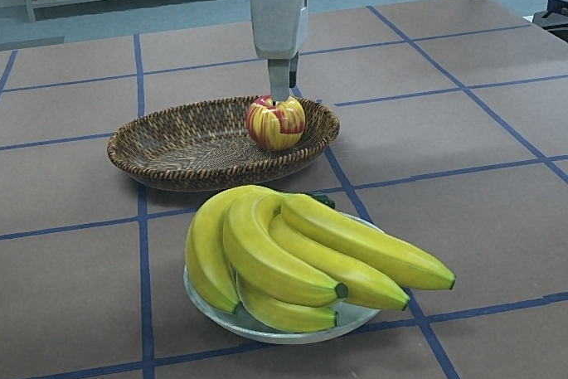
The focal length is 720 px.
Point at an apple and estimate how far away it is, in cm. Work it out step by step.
Position in the image: (274, 135)
Opposite edges: (245, 120), (304, 125)
Apparent size = √((304 - 245)² + (125 - 120)²) = 59 px
Physical size ≈ 7.5 cm
Distance = focal length × physical size / apparent size = 720 × 7.5 / 59 = 91.5 cm
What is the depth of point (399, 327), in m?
0.619
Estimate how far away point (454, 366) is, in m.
0.575
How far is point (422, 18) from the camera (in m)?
1.381
